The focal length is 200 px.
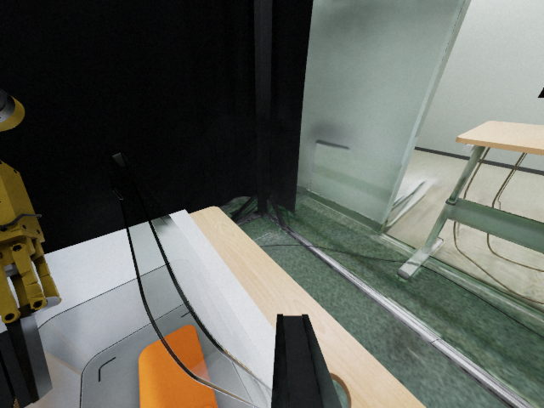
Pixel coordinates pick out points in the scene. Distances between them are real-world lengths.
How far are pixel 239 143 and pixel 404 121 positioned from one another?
43.27 inches

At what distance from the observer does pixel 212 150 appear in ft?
4.55

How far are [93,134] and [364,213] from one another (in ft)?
5.79

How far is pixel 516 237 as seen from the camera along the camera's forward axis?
91.6cm

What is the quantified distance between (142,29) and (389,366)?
1.82 metres

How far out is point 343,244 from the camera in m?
1.39

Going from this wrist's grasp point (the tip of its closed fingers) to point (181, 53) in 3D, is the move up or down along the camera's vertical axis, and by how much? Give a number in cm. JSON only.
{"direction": "up", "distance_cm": 86.5}

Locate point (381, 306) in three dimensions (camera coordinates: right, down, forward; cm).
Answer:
(54.4, 51.1, 98.4)

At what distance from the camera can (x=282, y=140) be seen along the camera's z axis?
56.07 inches

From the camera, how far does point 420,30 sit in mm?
985

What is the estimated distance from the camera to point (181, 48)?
3.310ft

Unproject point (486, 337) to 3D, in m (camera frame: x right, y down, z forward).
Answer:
(0.947, 0.587, 0.871)

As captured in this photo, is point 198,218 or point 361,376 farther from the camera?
point 198,218

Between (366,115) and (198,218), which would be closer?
(198,218)

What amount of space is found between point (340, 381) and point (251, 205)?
1630 millimetres

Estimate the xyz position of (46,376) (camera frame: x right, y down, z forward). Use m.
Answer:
(-0.216, 0.165, 0.189)

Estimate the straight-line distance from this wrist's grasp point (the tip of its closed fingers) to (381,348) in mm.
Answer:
978

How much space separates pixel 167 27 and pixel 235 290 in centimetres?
125.2

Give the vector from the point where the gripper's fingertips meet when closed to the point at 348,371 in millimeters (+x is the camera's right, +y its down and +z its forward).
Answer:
(93, 147, 137)

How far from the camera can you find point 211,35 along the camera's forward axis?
1092 mm

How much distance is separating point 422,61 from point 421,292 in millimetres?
1208

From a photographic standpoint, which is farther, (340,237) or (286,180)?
(286,180)

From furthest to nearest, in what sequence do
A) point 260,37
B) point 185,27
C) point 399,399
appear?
point 260,37, point 185,27, point 399,399

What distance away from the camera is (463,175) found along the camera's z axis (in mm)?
983

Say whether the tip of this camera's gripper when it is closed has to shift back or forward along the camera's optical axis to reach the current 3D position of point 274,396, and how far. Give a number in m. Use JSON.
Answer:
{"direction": "back", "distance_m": 0.053}

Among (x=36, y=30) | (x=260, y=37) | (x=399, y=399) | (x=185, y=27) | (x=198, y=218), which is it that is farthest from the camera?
(x=260, y=37)

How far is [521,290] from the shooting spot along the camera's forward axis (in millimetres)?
1069
